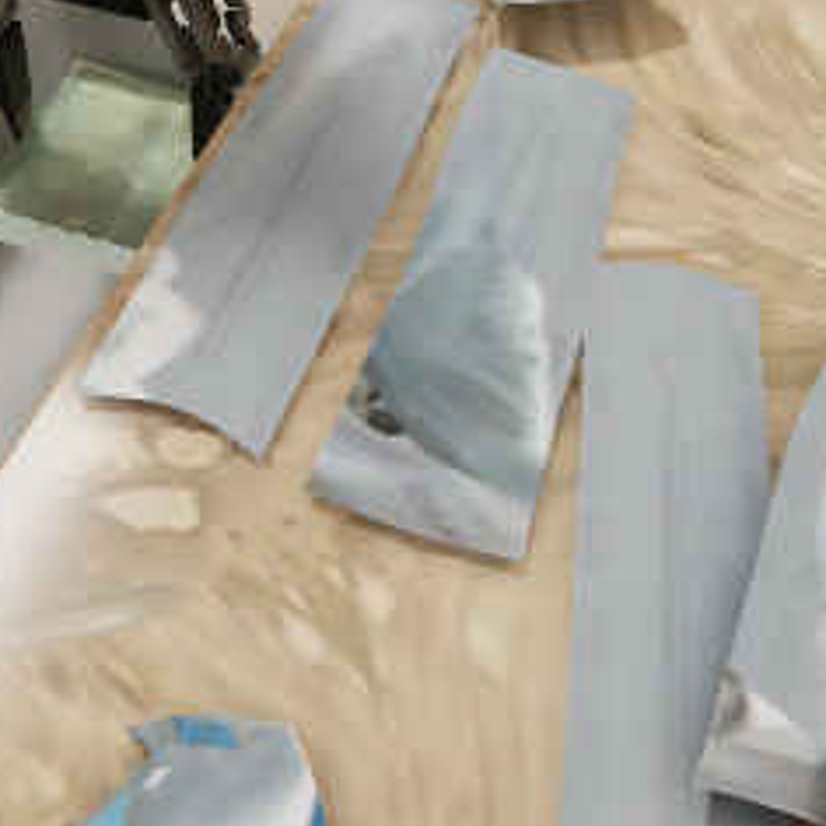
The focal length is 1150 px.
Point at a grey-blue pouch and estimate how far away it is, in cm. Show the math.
Location: (365, 103)
Edges: (210, 165), (367, 248)
Size in the image = sqrt((367 - 210)**2 + (248 - 165)**2) = 178 px
Physical size ~ 5.6 cm
Depth = focal length * physical size / size in the image = 1150 * 5.6 / 178 = 36.2 cm
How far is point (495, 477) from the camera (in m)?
0.29
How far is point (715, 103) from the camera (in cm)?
40.3
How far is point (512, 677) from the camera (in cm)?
26.5
